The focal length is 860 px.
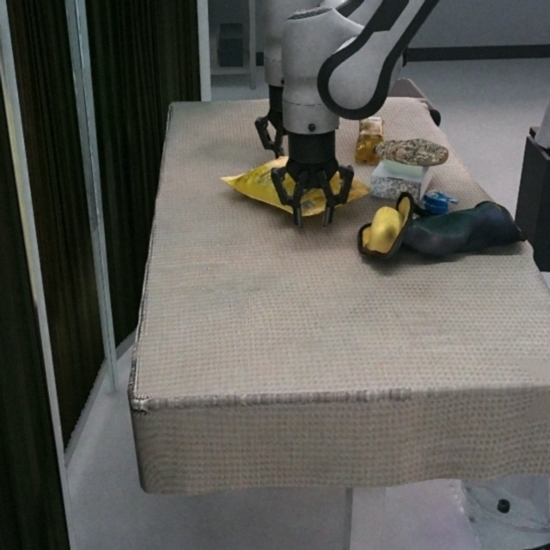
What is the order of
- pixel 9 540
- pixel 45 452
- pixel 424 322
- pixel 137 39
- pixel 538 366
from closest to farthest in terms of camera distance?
pixel 9 540, pixel 45 452, pixel 538 366, pixel 424 322, pixel 137 39

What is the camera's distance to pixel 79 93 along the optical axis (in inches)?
74.21

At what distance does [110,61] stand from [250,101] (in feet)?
1.109

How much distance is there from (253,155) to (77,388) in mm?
688

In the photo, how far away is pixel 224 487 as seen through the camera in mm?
1115

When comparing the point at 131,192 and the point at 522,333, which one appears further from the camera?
the point at 131,192

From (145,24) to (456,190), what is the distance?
956 millimetres

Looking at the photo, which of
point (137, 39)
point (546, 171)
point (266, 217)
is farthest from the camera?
point (137, 39)

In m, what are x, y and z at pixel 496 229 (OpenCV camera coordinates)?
(0.341, -0.071, 1.330)

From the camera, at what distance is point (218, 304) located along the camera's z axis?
1230 millimetres

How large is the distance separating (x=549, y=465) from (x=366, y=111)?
0.533m

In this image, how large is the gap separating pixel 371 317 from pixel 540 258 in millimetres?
781

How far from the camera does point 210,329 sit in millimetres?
1171

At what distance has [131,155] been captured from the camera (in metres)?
2.156

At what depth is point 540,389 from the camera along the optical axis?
106.5cm

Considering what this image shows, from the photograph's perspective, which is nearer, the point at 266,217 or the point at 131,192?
the point at 266,217

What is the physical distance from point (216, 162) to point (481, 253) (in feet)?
1.947

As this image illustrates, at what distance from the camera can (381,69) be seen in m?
1.159

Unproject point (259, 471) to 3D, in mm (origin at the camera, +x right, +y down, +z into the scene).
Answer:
(-19, 252, 1109)

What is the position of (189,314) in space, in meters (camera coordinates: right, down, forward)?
(-0.119, 0.056, 1.205)

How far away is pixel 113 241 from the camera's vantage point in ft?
7.043

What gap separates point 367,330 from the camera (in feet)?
3.831

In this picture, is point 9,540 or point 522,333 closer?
point 9,540
